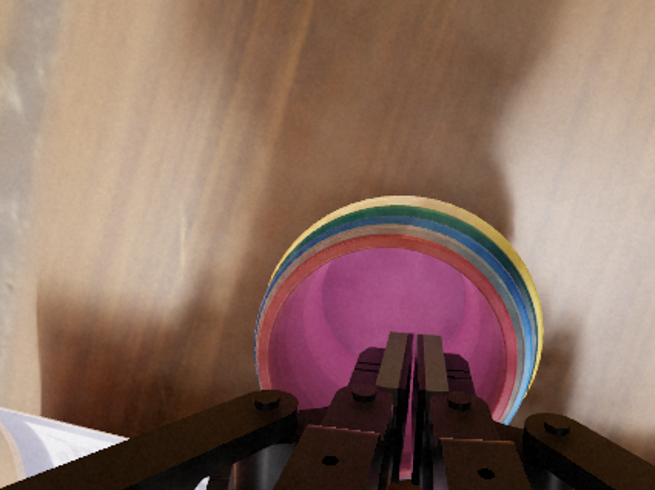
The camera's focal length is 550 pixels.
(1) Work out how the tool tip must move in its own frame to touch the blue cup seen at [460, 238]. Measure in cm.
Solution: right: 1.3 cm, then up: 3.7 cm, then forward: 0.6 cm
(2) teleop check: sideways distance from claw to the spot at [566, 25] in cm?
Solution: right: 5.2 cm
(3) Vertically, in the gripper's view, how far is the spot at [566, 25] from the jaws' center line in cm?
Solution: up: 10.3 cm
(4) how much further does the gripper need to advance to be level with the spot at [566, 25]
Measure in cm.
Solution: 6.1 cm
